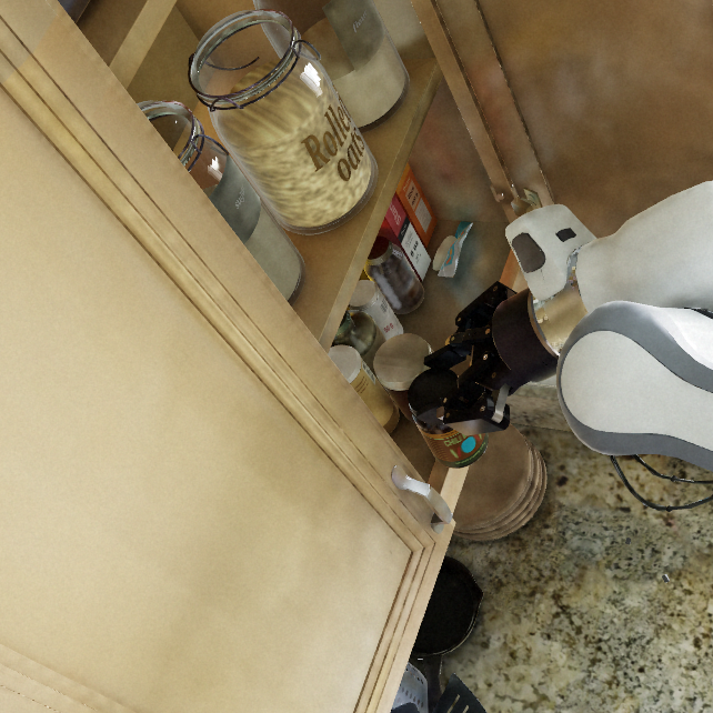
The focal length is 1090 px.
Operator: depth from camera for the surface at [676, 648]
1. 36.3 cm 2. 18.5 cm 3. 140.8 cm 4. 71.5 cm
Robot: 3
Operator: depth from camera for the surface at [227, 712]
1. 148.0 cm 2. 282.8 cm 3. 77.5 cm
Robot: 3
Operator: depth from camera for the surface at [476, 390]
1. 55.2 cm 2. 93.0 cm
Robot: 2
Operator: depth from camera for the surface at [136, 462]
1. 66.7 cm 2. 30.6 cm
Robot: 1
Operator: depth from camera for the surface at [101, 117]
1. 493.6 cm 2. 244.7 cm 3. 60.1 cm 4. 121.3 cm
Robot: 3
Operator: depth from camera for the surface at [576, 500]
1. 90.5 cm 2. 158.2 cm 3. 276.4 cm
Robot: 2
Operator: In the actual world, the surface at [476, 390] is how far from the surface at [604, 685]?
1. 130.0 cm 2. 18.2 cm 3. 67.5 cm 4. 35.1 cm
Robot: 3
